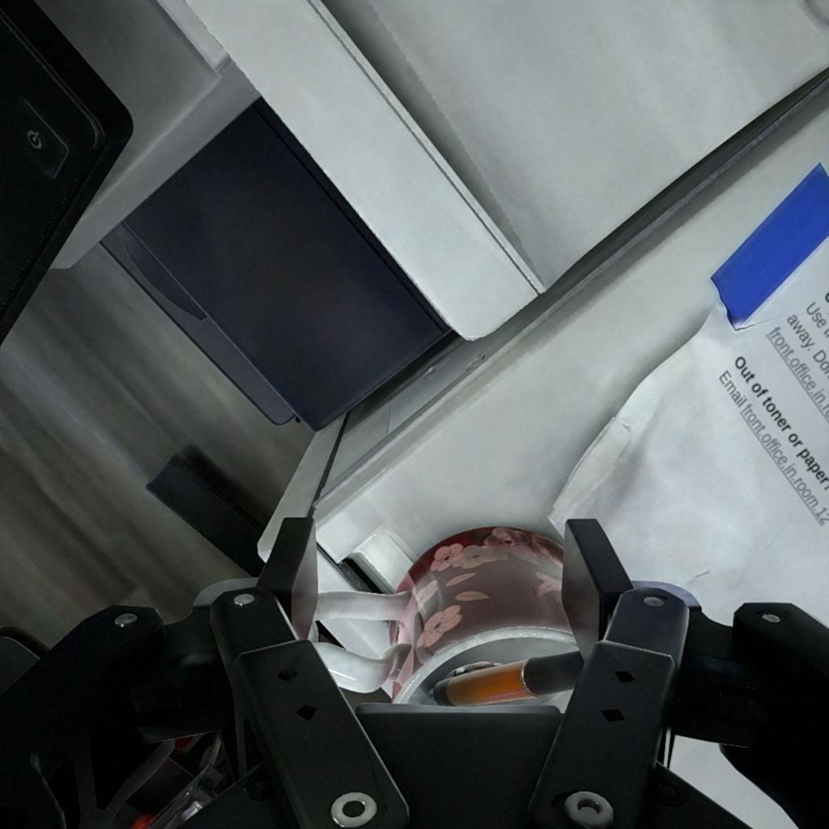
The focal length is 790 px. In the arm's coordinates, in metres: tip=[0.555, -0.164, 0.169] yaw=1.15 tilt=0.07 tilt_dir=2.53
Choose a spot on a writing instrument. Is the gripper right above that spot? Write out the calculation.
Writing instrument: pixel (495, 689)
Spot straight below the gripper: (422, 414)
Error right in the picture ~ 0.024 m
Error up in the picture ~ -0.081 m
Picture right, in the arm's axes = (cos(yaw), sin(yaw)) = (cos(1.15), sin(1.15)) = (0.408, 0.913)
Picture up, in the arm's axes = (-sin(yaw), cos(yaw)) = (-0.913, 0.408)
Move = error right * picture right + error up * picture up = 0.024 * (0.408, 0.913) + (-0.081) * (-0.913, 0.408) = (0.084, -0.011) m
Target = tip + move = (0.555, -0.164) + (0.084, -0.011) = (0.639, -0.175) m
Distance to move = sqrt(0.084**2 + (-0.011)**2) = 0.085 m
Lined up (within 0.02 m)? 0.085 >= 0.02, so no
